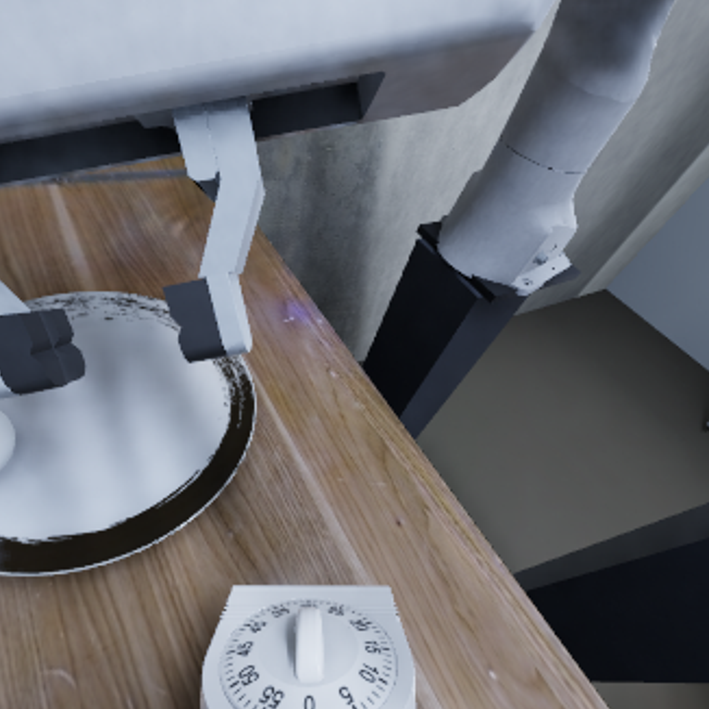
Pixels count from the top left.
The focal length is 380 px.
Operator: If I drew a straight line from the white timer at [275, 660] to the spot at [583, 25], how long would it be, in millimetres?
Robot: About 587 millimetres apart.
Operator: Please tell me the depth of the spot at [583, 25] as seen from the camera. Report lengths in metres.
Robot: The camera is 0.460 metres from the spot at [583, 25].
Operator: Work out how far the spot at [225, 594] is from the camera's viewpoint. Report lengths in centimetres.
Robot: 22.2 centimetres from the camera.
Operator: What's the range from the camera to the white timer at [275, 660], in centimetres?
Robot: 11.3 centimetres, roughly.
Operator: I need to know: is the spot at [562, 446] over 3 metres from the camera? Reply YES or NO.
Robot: NO.
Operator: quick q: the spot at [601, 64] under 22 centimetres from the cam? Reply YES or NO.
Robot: NO.
